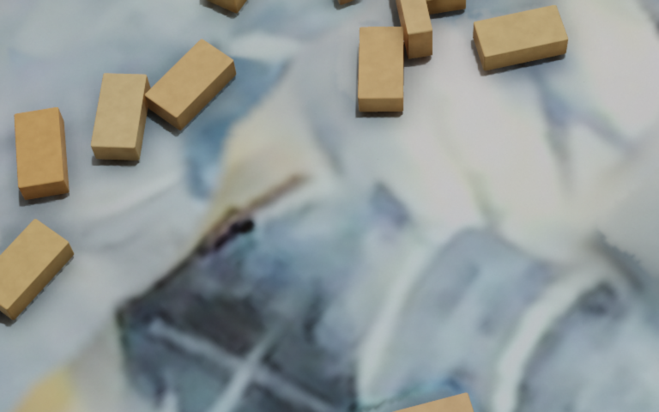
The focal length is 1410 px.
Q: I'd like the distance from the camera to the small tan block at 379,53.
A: The camera is 322 millimetres from the small tan block at 379,53.
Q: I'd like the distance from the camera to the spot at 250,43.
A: 333 millimetres, roughly.
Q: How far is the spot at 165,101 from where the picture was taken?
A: Close to 319 millimetres.
